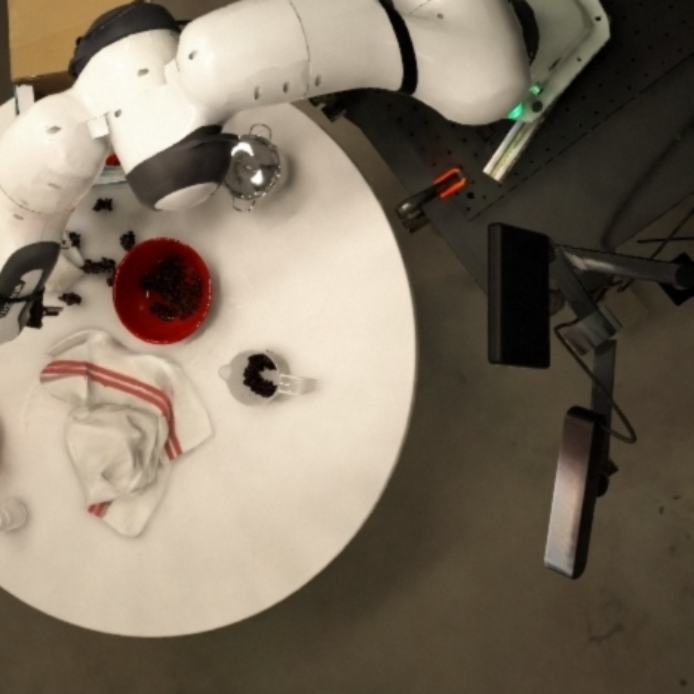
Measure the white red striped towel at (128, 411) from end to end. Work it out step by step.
Actual size ≈ 28.0 cm
Edge pixels: (100, 330), (160, 499)
Size in the image = sqrt((160 - 100)^2 + (499 - 330)^2) = 179 px
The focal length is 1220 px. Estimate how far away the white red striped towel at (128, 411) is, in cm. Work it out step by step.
Distance from the camera = focal length * actual size / size in the image = 1220 * 28.0 / 179 = 190.8 cm
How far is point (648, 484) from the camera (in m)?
2.347
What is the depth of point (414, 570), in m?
2.484
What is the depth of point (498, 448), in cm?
244.4
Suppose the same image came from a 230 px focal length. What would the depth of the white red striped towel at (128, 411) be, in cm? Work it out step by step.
Distance from the camera = focal length * actual size / size in the image = 230 * 28.0 / 179 = 36.0 cm
